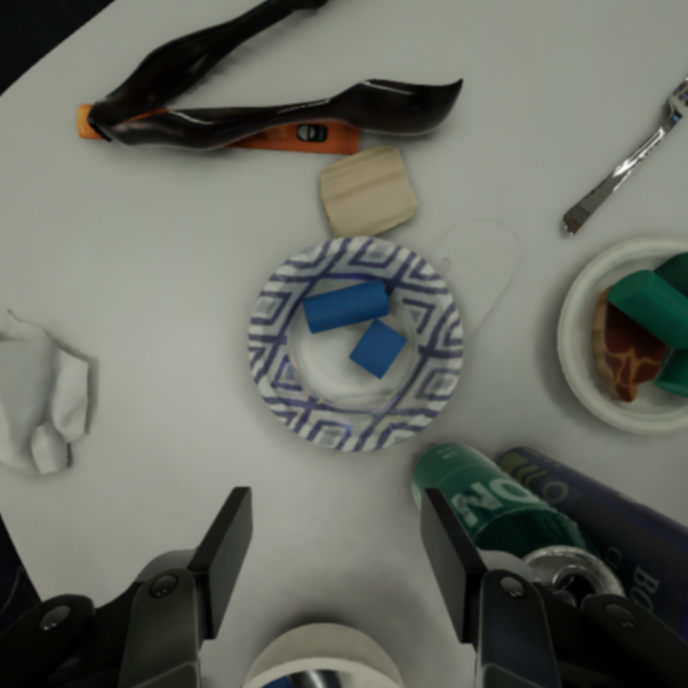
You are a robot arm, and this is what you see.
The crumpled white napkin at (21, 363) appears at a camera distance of 20.3 centimeters.
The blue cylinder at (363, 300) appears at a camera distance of 20.7 centimeters.
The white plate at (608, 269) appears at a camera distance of 23.3 centimeters.
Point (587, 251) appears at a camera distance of 24.7 centimeters.
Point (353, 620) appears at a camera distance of 23.9 centimeters.
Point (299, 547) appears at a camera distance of 23.7 centimeters.
